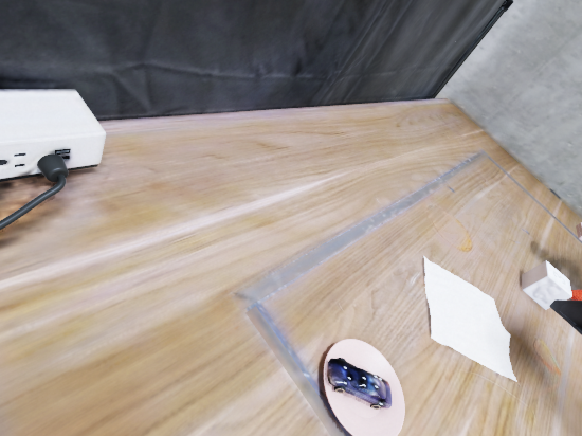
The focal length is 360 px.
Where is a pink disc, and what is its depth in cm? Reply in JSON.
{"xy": [356, 352], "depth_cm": 38.5}
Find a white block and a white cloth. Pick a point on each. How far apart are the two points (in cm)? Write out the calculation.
White block: pixel (553, 282), depth ≈ 63.4 cm
White cloth: pixel (487, 345), depth ≈ 50.9 cm
Difference across the image ≈ 19.5 cm
Depth difference = 63.4 - 50.9 = 12.5 cm
Total distance = sqrt(difference across the image^2 + depth difference^2) = sqrt(19.5^2 + 12.5^2) = 23.2 cm
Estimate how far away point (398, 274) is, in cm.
51.8
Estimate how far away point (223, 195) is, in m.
0.449
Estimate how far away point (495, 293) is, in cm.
61.5
